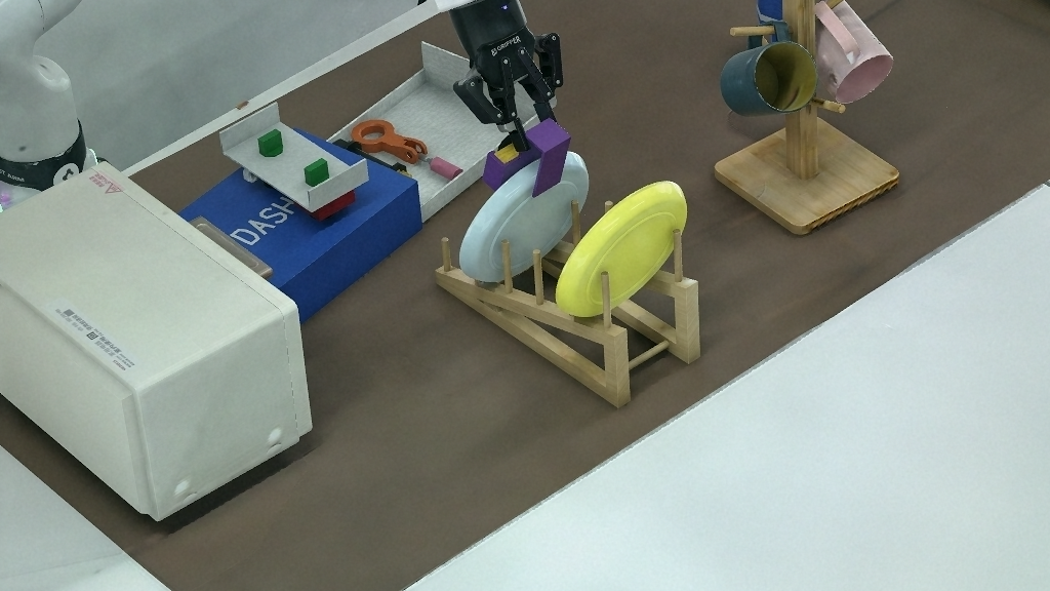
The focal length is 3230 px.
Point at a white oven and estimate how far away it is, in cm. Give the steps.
Pixel: (158, 312)
Edge pixels: (54, 439), (228, 236)
Span in the image = sqrt((228 - 54)**2 + (439 - 236)**2) = 267 px
Physical span ~ 28.6 cm
Distance = focal length * physical span / span in the image = 3230 * 28.6 / 267 = 346.0 cm
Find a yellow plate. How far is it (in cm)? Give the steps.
Pixel: (635, 235)
Edge pixels: (562, 310), (682, 190)
Span in the image = sqrt((682 - 562)**2 + (310 - 190)**2) = 170 px
Physical span ~ 18.1 cm
Distance = focal length * physical span / span in the image = 3230 * 18.1 / 170 = 343.9 cm
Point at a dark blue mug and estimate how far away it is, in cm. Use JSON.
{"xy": [762, 88], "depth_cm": 372.4}
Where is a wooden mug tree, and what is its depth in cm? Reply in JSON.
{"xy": [799, 156], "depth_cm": 376.5}
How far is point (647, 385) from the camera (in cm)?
353.5
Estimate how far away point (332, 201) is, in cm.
367.2
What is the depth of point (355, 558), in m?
3.351
